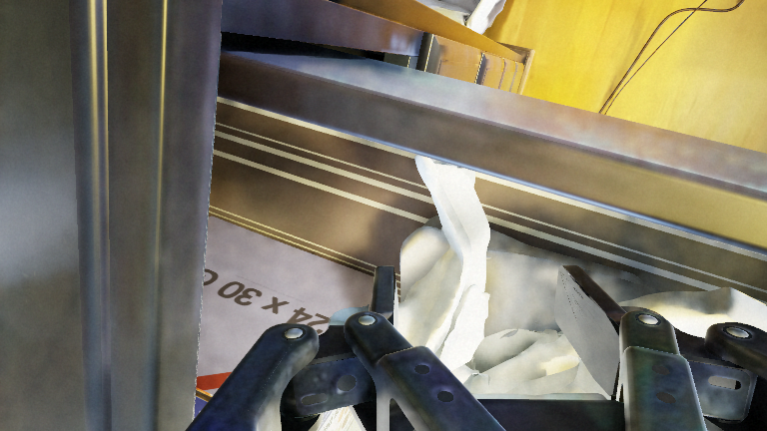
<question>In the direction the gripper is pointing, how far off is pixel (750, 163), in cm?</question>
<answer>0.7 centimeters</answer>
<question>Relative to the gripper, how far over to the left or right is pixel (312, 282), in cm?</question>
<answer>Left by 8.0 centimeters</answer>
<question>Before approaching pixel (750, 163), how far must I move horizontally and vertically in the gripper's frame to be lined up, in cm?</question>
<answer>Right by 9.7 centimeters and up by 4.5 centimeters</answer>
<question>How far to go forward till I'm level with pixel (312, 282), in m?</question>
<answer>0.108 meters</answer>
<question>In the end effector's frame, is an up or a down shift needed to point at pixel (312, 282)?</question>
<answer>Down</answer>
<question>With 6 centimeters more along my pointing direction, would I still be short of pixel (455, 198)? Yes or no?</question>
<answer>No</answer>
